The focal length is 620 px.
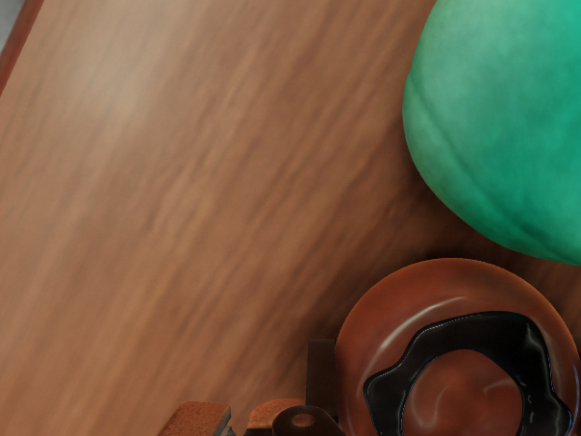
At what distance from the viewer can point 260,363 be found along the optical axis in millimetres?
170

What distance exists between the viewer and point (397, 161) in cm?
15.6

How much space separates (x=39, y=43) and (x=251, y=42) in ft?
0.171

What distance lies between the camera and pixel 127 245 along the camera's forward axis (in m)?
0.164

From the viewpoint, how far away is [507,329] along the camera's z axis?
0.136 meters

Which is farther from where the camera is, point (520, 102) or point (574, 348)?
point (574, 348)

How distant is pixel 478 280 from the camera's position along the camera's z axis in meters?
0.141

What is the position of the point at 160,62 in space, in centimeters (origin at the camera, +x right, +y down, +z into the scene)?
(-3.2, -3.8, 15.2)

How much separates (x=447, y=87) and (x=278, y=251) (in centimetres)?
6.9

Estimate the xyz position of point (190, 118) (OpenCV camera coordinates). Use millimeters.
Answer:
(-25, -25, 155)

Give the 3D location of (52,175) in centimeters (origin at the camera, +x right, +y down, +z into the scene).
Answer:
(-6.1, -1.1, 16.0)

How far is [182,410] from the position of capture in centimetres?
11.6

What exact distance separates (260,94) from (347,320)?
60 millimetres

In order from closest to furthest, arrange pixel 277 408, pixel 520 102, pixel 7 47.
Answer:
pixel 520 102
pixel 277 408
pixel 7 47

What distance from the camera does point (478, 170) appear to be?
0.109 meters

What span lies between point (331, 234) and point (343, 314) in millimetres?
22

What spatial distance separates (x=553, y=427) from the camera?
0.141 metres

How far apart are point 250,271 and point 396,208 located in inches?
1.64

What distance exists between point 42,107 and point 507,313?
12.2 centimetres

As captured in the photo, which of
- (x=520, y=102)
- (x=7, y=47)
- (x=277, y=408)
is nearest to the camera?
(x=520, y=102)

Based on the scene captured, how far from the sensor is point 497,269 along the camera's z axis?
148 mm

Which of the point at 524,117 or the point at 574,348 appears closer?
the point at 524,117
